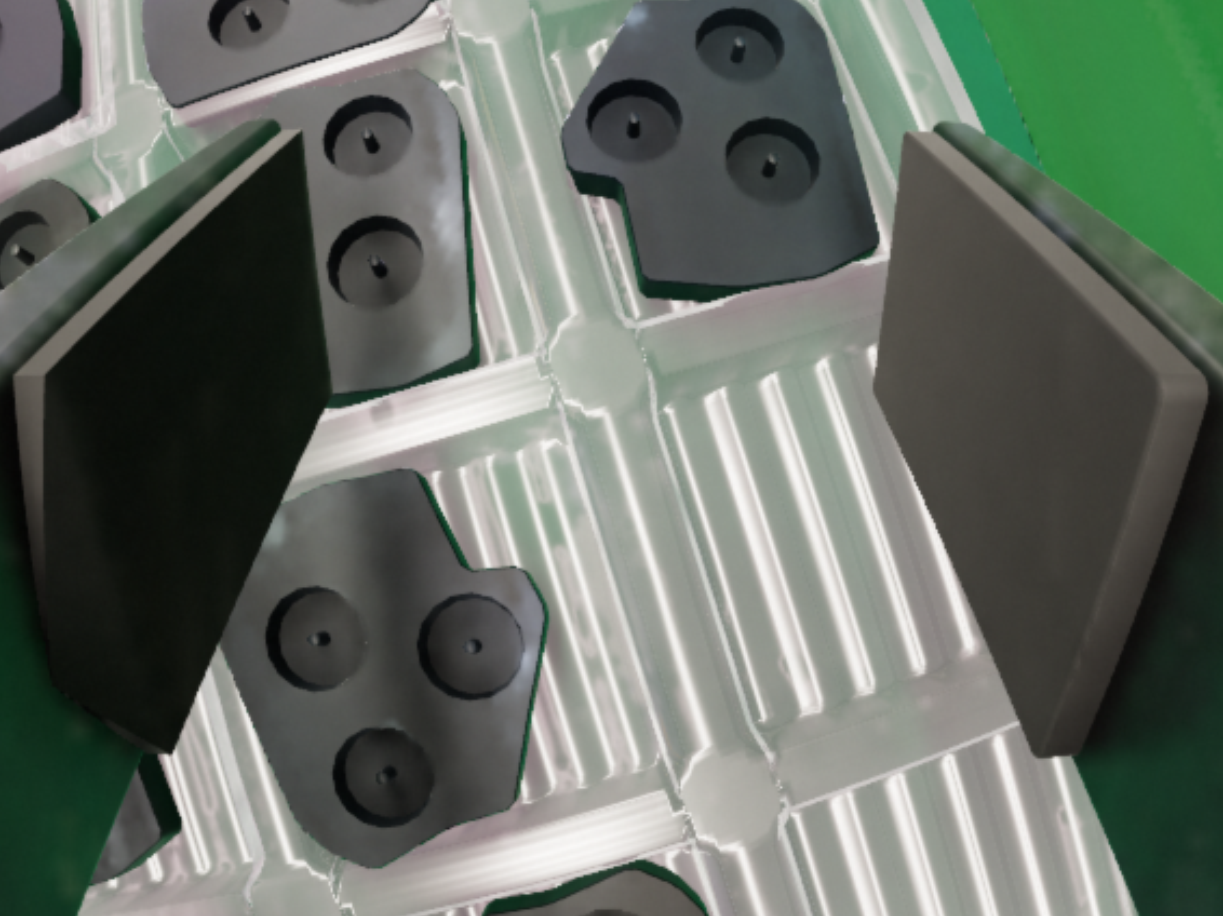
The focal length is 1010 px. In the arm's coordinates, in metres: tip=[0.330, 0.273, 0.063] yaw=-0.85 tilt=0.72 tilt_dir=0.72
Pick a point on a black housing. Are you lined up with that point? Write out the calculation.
Black housing: pixel (703, 204)
Spot straight below the gripper: (606, 352)
Gap right in the image ≈ 0.013 m
Gap up in the image ≈ 0.021 m
Image right, in the arm's axes = (cos(yaw), sin(yaw)) = (cos(-0.85), sin(-0.85)) = (0.660, -0.751)
Image up, in the arm's axes = (-sin(yaw), cos(yaw)) = (0.751, 0.660)
Move = gap right · image right + gap up · image up = 0.013 · (0.660, -0.751) + 0.021 · (0.751, 0.660) = (0.024, 0.004) m
Target = tip + move = (0.330, 0.273) + (0.024, 0.004) = (0.354, 0.277) m
Length of the move = √(0.024² + 0.004²) = 0.024 m
Lined up (within 0.02 m)? 0.024 ≥ 0.02, so no
